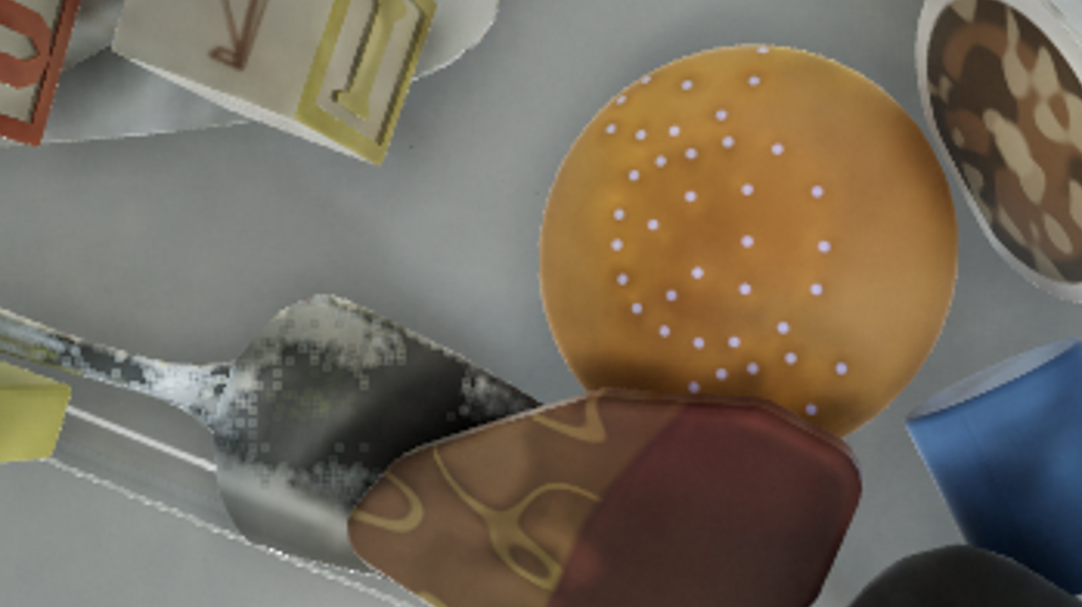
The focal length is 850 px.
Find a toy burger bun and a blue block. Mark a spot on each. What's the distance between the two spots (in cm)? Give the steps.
Toy burger bun: pixel (748, 277), depth: about 13.1 cm
Blue block: pixel (1043, 462), depth: about 11.6 cm
Gap in the image plane: about 4.8 cm
Depth gap = 13.1 - 11.6 = 1.5 cm
Distance = sqrt(gap in the image plane^2 + depth gap^2) = sqrt(4.8^2 + 1.5^2) = 5.0 cm
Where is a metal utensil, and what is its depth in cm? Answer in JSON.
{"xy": [280, 466], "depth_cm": 15.3}
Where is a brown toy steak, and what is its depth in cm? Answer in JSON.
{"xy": [643, 487], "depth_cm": 13.3}
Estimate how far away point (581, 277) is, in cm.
13.8
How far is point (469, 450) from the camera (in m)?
0.138
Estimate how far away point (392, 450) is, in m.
0.152
